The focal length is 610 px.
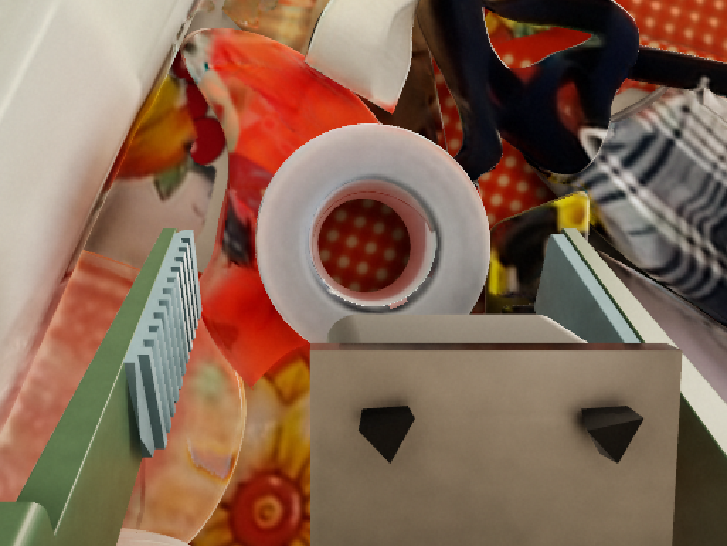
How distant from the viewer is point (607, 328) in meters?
0.12

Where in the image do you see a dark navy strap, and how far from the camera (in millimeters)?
[573, 88], 218 millimeters

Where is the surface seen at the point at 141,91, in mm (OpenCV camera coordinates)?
(-75, -61, 194)

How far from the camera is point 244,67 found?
20.7 cm

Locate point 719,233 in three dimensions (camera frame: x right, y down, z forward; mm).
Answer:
(117, -14, 210)

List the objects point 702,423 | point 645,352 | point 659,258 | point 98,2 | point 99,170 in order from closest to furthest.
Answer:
point 645,352 → point 702,423 → point 98,2 → point 99,170 → point 659,258

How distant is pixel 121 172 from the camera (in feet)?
0.69

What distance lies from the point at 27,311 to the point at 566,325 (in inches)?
5.82

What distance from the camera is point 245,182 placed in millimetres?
207

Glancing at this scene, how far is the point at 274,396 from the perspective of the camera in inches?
8.09

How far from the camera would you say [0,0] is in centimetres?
12.7

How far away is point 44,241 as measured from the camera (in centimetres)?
17.0

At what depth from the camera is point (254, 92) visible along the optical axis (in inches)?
8.20

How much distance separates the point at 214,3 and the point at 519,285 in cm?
15.3

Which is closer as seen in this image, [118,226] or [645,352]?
[645,352]

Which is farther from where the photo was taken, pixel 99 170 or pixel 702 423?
pixel 99 170
